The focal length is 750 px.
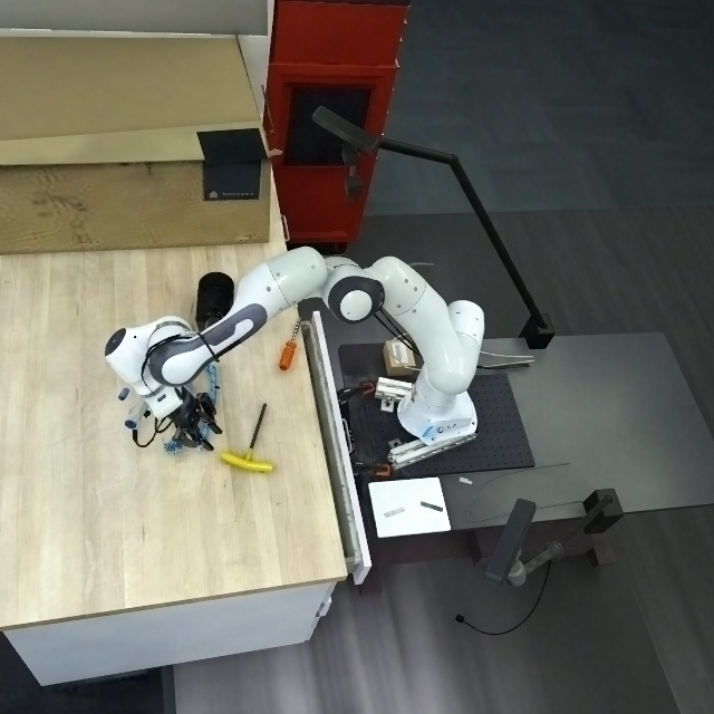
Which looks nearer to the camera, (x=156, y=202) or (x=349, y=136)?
(x=349, y=136)

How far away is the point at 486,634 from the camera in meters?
2.548

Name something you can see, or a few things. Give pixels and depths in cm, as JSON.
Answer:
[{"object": "white square slab", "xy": [422, 508], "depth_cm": 197.2}, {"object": "yellow wrench", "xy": [266, 469], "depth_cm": 180.8}, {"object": "brown cardboard box", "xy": [194, 157], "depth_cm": 190.8}]

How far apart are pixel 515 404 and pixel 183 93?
1.291 metres

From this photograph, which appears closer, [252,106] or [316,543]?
[316,543]

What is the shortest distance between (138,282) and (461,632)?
61.36 inches

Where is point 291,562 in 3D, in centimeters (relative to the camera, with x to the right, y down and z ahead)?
(-14.9, 47.0, 170.7)

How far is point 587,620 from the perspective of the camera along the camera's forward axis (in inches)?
103.58

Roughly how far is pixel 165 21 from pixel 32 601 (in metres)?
1.637

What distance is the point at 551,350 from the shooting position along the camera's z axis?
2.357 meters

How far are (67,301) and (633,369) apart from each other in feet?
5.578

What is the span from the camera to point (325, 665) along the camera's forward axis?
2.409 meters

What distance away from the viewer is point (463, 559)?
268.3cm

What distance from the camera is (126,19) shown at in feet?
7.151

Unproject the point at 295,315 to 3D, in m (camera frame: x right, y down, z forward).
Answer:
(-0.174, -0.117, 2.098)

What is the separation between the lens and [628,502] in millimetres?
2098

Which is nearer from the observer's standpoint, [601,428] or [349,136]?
[349,136]

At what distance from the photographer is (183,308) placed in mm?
2049
